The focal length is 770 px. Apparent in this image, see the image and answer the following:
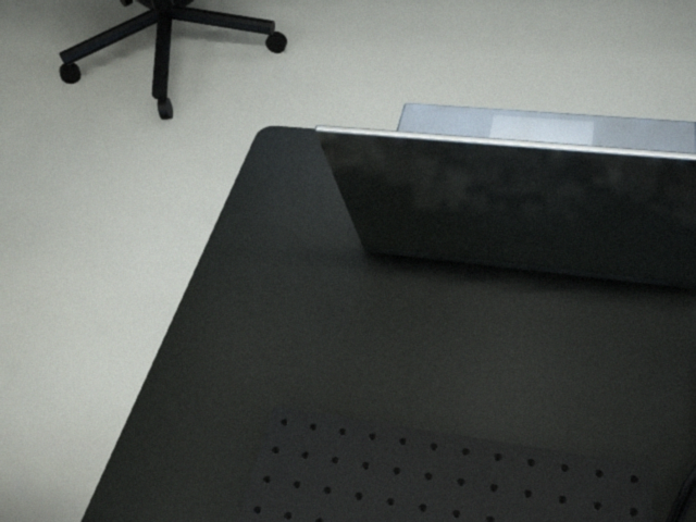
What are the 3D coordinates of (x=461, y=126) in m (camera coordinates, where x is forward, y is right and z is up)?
(0.841, 0.124, 0.146)

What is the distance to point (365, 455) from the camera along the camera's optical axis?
0.623 m

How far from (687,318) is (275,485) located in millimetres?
383

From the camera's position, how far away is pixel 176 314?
2.465ft

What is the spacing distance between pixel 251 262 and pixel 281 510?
0.265 meters

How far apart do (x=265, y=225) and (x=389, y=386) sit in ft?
0.767

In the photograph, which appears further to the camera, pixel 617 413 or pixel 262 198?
pixel 262 198

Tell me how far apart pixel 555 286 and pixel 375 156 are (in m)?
0.238

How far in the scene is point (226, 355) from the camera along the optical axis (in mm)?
715

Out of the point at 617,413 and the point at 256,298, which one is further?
the point at 256,298

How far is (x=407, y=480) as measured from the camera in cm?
60.6

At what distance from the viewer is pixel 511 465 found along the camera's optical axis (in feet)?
1.976

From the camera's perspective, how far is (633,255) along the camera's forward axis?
0.653 m

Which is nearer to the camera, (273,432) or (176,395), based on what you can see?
(273,432)

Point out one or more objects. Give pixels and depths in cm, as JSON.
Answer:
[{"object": "laptop", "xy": [617, 195], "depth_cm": 56.7}]

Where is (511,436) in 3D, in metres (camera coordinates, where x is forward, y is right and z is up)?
(0.631, 0.134, -0.143)

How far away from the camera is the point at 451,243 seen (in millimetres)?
707

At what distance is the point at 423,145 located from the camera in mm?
557
